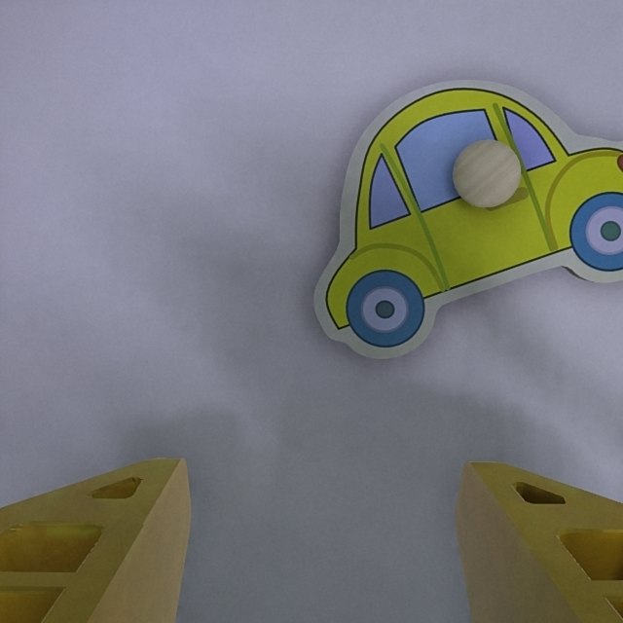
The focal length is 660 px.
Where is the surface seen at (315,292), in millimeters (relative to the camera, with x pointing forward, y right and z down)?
(137, 1, -4)

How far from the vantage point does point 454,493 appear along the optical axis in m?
0.14

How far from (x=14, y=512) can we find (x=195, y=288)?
0.07 metres

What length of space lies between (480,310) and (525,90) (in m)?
0.05

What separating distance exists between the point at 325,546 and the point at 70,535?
8.0 cm

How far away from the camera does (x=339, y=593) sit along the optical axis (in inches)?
5.76

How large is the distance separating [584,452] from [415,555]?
43 mm

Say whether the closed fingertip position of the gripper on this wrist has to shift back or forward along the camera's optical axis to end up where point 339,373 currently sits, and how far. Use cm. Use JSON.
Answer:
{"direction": "forward", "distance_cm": 4.3}

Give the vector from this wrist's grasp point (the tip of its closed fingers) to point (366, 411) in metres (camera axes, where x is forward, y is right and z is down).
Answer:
(0.043, 0.010, -0.005)

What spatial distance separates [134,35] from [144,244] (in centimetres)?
4.3

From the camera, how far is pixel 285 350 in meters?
0.14

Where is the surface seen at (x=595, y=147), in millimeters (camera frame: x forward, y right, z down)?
(132, 57, -33)

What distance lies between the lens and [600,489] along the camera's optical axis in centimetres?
14.2

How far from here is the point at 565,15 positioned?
0.13 meters

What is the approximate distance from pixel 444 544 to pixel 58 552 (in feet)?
0.30

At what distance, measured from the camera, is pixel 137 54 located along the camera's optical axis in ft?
0.45

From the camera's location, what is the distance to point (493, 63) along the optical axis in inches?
5.31

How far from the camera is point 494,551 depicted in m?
0.08

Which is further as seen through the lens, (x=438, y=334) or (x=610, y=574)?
(x=438, y=334)

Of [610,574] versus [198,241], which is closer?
[610,574]

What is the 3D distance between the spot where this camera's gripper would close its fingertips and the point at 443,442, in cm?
5.1

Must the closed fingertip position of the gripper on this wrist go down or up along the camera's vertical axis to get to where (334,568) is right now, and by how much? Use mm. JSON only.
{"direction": "down", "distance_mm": 31}

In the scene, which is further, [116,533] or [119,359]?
[119,359]

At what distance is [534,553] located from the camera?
0.230ft

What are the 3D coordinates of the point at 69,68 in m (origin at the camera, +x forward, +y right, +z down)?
(0.138, -0.051, -0.051)
